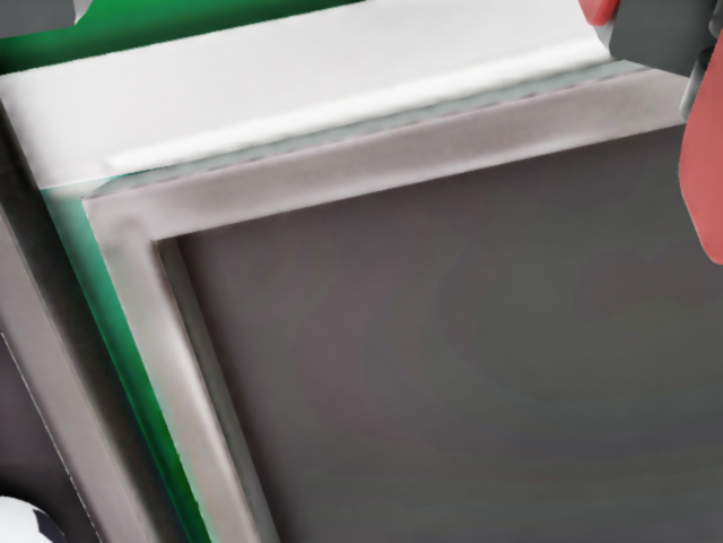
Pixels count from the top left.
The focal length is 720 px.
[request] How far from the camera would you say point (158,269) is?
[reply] Approx. 233 mm
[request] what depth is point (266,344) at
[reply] Approx. 262 mm
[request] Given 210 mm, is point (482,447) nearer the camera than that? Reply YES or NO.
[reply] NO
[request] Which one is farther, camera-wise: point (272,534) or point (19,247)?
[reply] Point (272,534)
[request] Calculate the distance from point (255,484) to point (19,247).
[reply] Approx. 122 mm
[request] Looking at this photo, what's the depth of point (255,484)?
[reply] Approx. 277 mm
